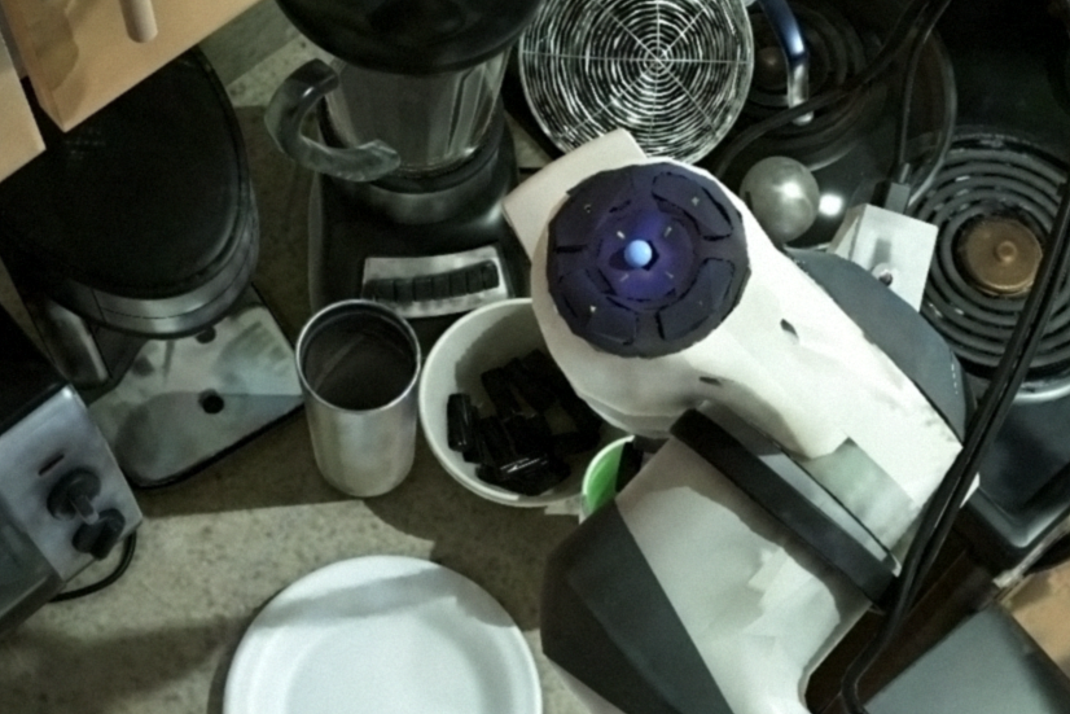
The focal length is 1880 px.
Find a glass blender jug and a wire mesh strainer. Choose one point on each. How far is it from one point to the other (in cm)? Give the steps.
Glass blender jug: at (373, 130), depth: about 122.9 cm
Wire mesh strainer: at (732, 115), depth: about 122.1 cm
Offset in the image plane: about 23.5 cm
Depth offset = 122.9 - 122.1 = 0.8 cm
Distance = sqrt(offset in the image plane^2 + depth offset^2) = sqrt(23.5^2 + 0.8^2) = 23.5 cm
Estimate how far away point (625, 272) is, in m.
0.626
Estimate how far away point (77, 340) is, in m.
1.292
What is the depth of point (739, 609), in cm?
64.3
